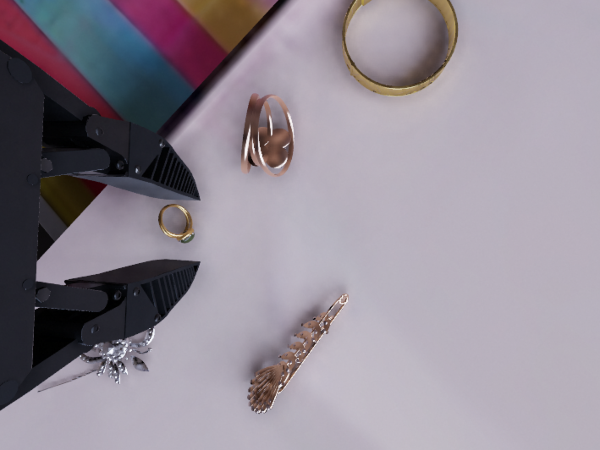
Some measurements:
Order the silver rhinestone brooch located at column 115, row 353 and the spot at column 19, row 60 by distance to the camera: which is closest? -> The spot at column 19, row 60
Is the rose gold brooch located at column 277, row 380 farther from the camera than the spot at column 74, row 153, or is it the other way around? -> The rose gold brooch located at column 277, row 380
The spot at column 49, row 315 or the spot at column 298, row 336: which one is nearer the camera? -> The spot at column 49, row 315
what depth is the rose gold ring located at column 276, row 156 at
(in inches) -> 6.7 in
